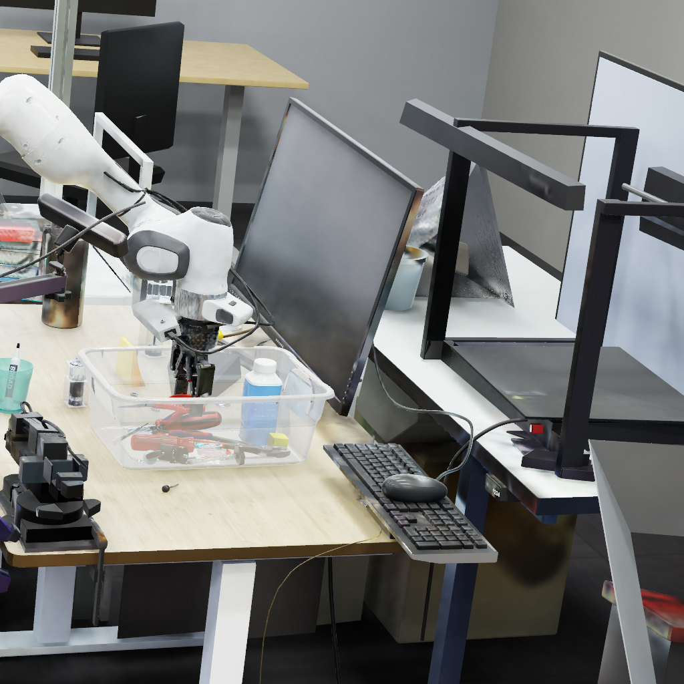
**Question:** How far from the camera would you say the black computer monitor at (319, 307) is? In cm, please.
**Answer:** 360 cm.

**Question:** Estimate the camera's range to the mouse at (413, 493). In cm, please.
**Answer:** 307 cm.

**Question:** Report the depth value at point (408, 614). In cm, please.
**Answer:** 450 cm.

